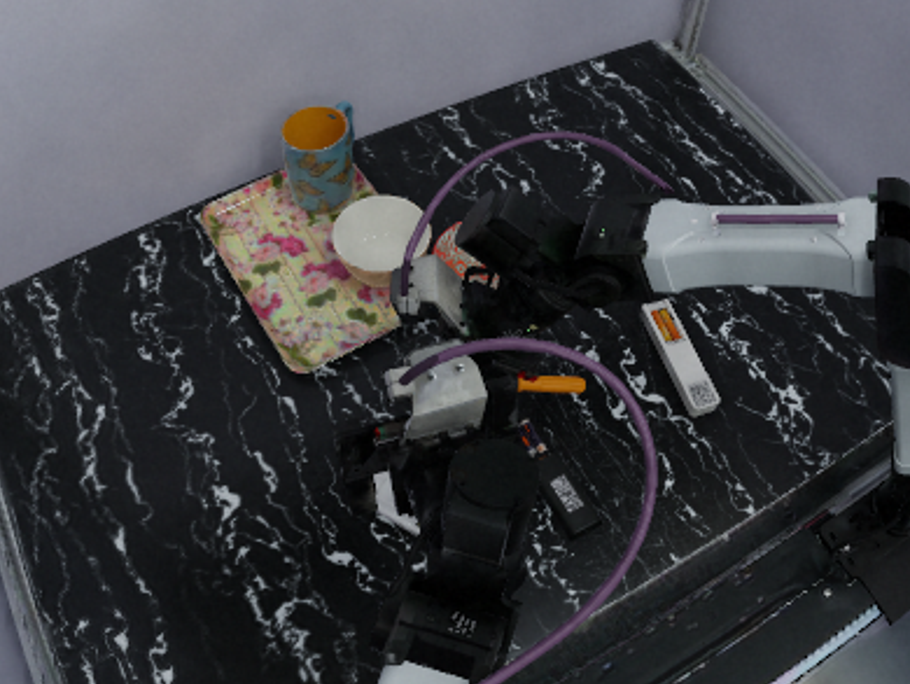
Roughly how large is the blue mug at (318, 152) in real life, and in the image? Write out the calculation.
True size: about 13.6 cm
Endpoints: (314, 105), (325, 212)
Apparent size = sqrt((325 - 314)^2 + (212 - 105)^2) = 108 px
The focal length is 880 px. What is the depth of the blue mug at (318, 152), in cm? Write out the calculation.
Distance from the camera = focal length * true size / apparent size = 880 * 13.6 / 108 = 110.8 cm
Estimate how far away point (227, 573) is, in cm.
86.0
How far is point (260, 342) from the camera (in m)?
1.008
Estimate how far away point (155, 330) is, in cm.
100.9
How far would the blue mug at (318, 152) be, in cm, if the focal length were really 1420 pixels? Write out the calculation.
Distance from the camera = focal length * true size / apparent size = 1420 * 13.6 / 108 = 178.8 cm
